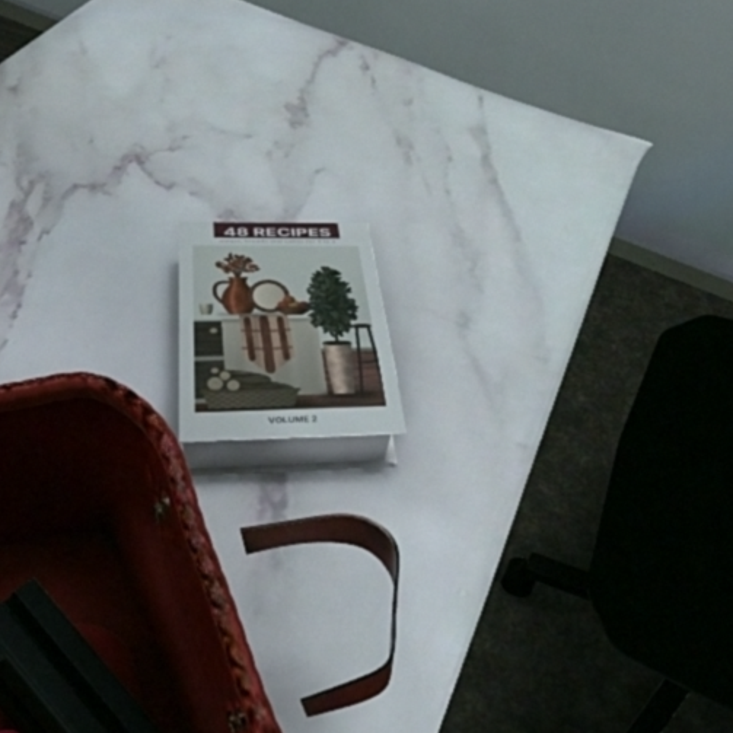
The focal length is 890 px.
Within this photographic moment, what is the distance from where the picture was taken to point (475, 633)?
53.34 inches

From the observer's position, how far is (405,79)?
3.190 ft

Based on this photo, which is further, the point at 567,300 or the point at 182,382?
the point at 567,300

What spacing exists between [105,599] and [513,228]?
49.4 centimetres

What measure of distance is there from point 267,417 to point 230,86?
17.83 inches

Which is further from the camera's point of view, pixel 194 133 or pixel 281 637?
pixel 194 133

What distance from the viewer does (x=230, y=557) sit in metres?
0.590

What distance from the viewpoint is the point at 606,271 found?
1.915 meters

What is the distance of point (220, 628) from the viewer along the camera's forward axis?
394 millimetres

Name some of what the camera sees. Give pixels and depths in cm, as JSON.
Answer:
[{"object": "white box", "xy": [314, 328], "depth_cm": 66.8}]

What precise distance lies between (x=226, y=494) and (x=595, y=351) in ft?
4.173

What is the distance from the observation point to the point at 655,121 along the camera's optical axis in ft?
5.624

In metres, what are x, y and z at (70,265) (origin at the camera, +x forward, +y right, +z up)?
(0.738, -0.241, 0.082)

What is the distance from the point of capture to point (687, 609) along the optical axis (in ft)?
3.020

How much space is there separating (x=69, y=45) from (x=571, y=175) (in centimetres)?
53.2

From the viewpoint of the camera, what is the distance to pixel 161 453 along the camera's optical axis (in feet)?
1.473

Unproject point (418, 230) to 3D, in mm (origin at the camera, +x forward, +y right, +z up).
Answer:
(818, 48, 124)
